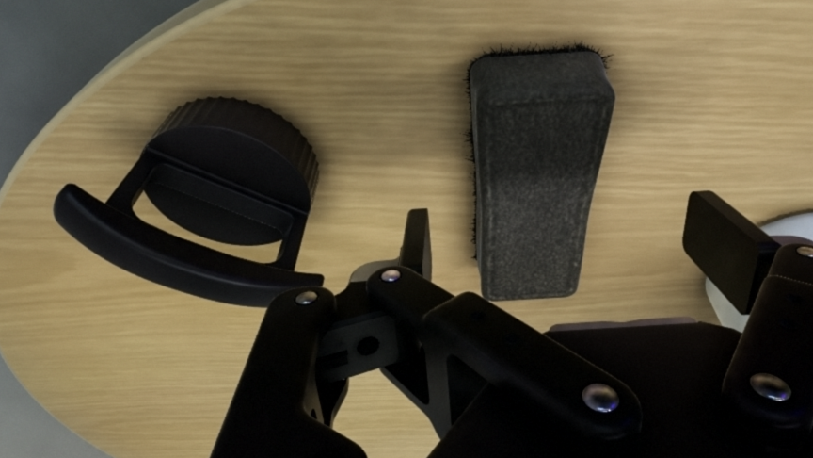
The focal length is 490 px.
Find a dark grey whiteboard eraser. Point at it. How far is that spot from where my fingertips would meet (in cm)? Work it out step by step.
Where the fingertips would meet: at (550, 209), depth ≈ 17.2 cm
Dark grey whiteboard eraser: at (534, 96), depth ≈ 16.9 cm
Forward = object depth − fingertip depth = 16.9 − 17.2 = -0.3 cm
Right of the fingertips ≈ -0.6 cm
Down from the fingertips ≈ -3.9 cm
Straight-line distance = √(forward² + right² + down²) = √((-0.3)² + (-0.6)² + (-3.9)²) = 4.0 cm
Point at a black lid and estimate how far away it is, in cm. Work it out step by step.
Pixel: (190, 165)
Opposite edges: (177, 290), (224, 98)
Apparent size = √((224 − 177)² + (290 − 98)²) = 198 px
Physical size ≈ 7.5 cm
Distance = focal length × physical size ÷ apparent size = 490 × 7.5 ÷ 198 = 18.6 cm
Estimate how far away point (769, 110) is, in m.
0.21
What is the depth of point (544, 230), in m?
0.22
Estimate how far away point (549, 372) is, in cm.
7.7
